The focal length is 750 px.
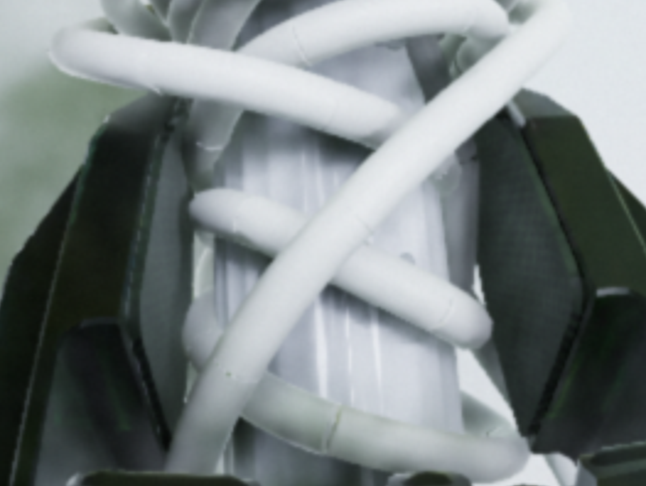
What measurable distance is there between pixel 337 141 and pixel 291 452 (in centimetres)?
3.4

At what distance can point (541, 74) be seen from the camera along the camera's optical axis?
226 millimetres

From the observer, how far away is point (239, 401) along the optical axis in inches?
2.74

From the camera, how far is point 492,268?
0.092 meters

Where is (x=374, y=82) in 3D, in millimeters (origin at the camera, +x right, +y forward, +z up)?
(6, 85, 18)

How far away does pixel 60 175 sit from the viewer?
0.566 feet

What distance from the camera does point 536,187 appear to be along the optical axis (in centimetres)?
7.3

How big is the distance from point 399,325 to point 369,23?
0.103 feet

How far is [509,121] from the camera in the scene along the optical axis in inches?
3.26

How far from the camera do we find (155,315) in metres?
0.071

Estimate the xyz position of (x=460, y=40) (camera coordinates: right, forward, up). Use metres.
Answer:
(0.018, 0.096, 0.027)

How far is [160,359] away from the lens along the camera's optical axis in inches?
2.85

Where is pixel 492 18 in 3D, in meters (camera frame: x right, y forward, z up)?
(0.019, 0.078, 0.024)

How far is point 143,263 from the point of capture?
66 millimetres
